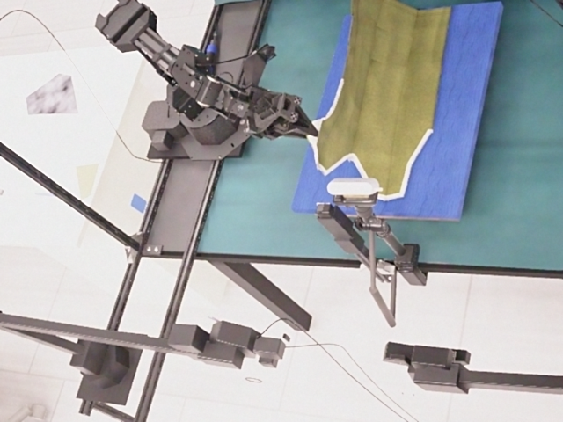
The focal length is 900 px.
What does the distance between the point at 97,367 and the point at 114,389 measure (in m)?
0.069

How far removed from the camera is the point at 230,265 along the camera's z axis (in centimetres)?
227.0

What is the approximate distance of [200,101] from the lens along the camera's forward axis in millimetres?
1556

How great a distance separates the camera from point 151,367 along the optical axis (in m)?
1.897

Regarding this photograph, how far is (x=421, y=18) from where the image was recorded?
1921 millimetres

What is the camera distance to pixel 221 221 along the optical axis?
201.7cm

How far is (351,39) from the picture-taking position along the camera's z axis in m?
1.727

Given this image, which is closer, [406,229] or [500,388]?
[500,388]

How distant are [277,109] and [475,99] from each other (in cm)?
45.1

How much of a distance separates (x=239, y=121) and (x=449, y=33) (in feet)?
1.720

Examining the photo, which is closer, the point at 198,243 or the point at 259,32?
the point at 198,243

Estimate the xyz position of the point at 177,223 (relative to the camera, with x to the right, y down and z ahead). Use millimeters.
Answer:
(-242, 30, 2077)

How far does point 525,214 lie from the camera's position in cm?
168.4

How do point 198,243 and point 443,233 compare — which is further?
point 198,243

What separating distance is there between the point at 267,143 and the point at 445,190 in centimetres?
50.8

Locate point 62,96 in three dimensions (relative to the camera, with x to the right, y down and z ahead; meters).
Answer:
(-0.613, -0.322, 2.509)

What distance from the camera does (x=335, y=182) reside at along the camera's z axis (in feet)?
5.011
